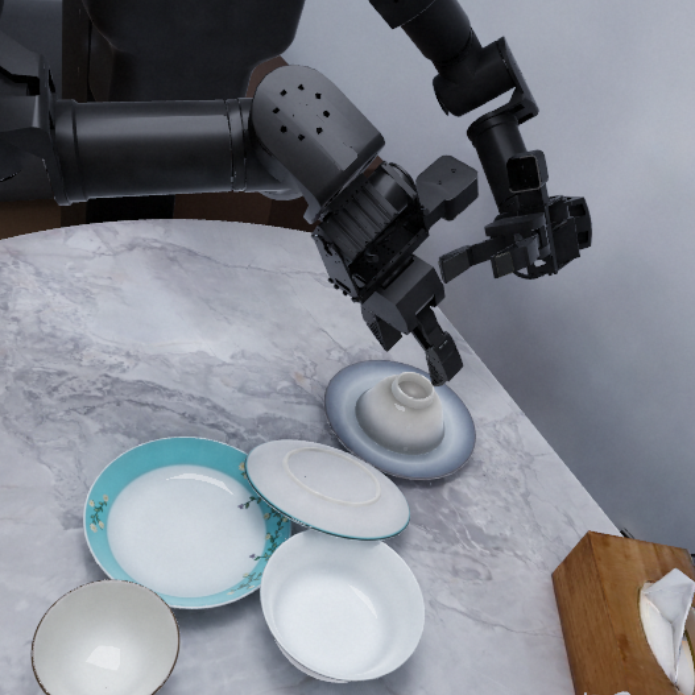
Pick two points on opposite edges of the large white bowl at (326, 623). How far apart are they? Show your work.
True size ~ 15.7 cm
Edges: (260, 595), (424, 623)
Apparent size = sqrt((424 - 260)**2 + (623 - 595)**2) = 166 px
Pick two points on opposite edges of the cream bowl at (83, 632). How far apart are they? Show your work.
True size ~ 11.4 cm
Edges: (31, 647), (179, 647)
Apparent size = 179 - 31 = 148 px
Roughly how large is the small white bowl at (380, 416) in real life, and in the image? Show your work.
True size ~ 10.5 cm
Edges: (381, 380), (423, 453)
Apparent size = sqrt((423 - 381)**2 + (453 - 380)**2) = 84 px
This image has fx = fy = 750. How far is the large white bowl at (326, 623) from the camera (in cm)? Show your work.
Distance = focal length * true size / apparent size = 750 * 15.7 / 166 = 70.9 cm
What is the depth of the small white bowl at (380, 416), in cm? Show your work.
Distance = focal length * true size / apparent size = 750 * 10.5 / 84 = 93.8 cm
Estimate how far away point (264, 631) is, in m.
0.721
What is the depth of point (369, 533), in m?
0.750
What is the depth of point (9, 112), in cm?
53.3
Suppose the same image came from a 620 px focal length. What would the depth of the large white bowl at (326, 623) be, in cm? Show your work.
Distance = focal length * true size / apparent size = 620 * 15.7 / 166 = 58.6 cm
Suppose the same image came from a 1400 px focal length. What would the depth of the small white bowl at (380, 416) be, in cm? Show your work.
Distance = focal length * true size / apparent size = 1400 * 10.5 / 84 = 175.0 cm
